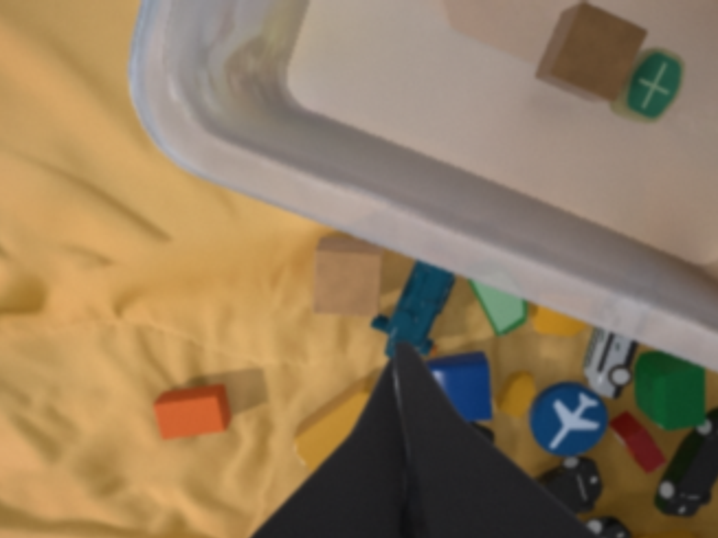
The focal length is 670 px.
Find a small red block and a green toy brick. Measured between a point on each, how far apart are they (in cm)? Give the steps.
Small red block: at (640, 438), depth ≈ 33.6 cm
Green toy brick: at (657, 372), depth ≈ 32.4 cm
Offset in the image plane ≈ 3.4 cm
Depth offset = 33.6 − 32.4 = 1.2 cm
Distance = √(offset in the image plane² + depth offset²) = √(3.4² + 1.2²) = 3.6 cm
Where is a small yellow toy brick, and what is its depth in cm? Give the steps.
Pixel: (517, 389)
Opposite edges: (505, 412), (528, 371)
Span in the image = √((528 − 505)² + (412 − 371)²) = 47 px
Real span ≈ 2.4 cm
Distance = focal length × real span / span in the image = 670 × 2.4 / 47 = 34.2 cm
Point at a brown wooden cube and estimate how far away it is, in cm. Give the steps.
Pixel: (343, 264)
Opposite edges: (345, 315), (349, 238)
Span in the image = √((349 − 345)² + (315 − 238)²) = 77 px
Real span ≈ 3.7 cm
Distance = focal length × real span / span in the image = 670 × 3.7 / 77 = 32.2 cm
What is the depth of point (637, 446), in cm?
33.7
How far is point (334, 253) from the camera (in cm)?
29.6
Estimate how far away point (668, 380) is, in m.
0.319
